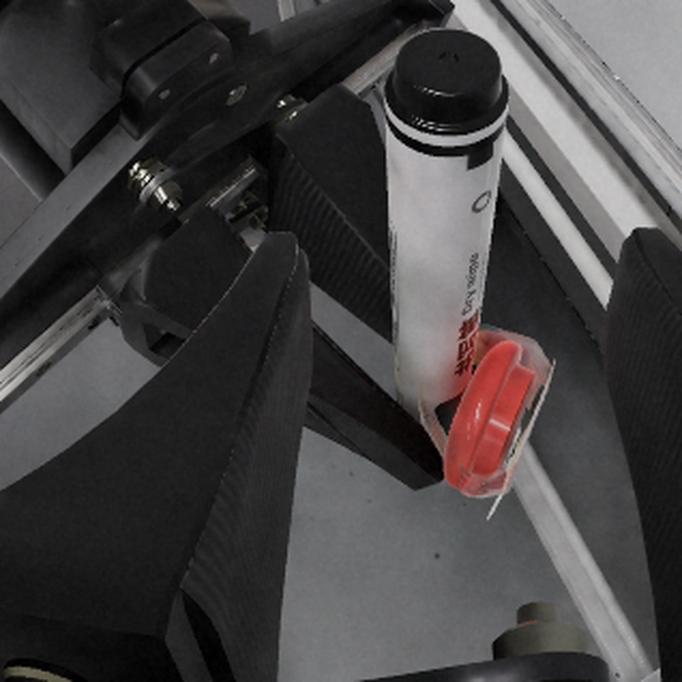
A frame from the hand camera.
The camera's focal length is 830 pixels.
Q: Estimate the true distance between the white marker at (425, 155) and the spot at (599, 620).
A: 53.8 centimetres
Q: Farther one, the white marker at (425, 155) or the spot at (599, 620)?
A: The spot at (599, 620)
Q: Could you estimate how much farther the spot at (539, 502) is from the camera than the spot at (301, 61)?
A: 43.0 centimetres
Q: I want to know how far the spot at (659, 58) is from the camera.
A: 22.6 centimetres
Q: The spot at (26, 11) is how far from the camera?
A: 14.7 centimetres
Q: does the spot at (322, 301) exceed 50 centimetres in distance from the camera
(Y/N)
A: Y
